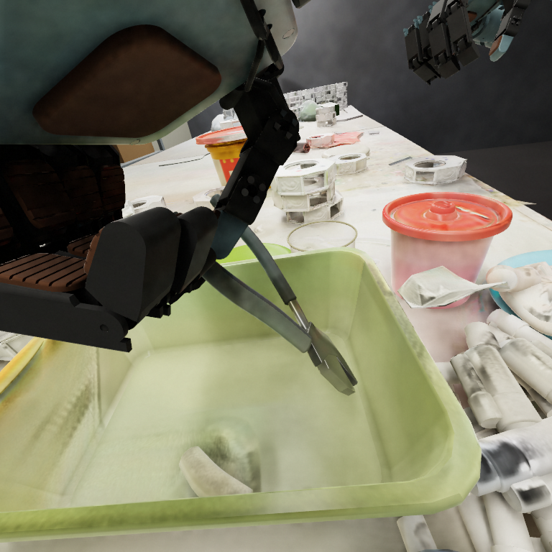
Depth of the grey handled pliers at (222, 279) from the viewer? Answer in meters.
0.147
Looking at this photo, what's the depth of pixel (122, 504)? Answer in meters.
0.120
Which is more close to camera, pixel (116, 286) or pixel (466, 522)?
pixel (116, 286)
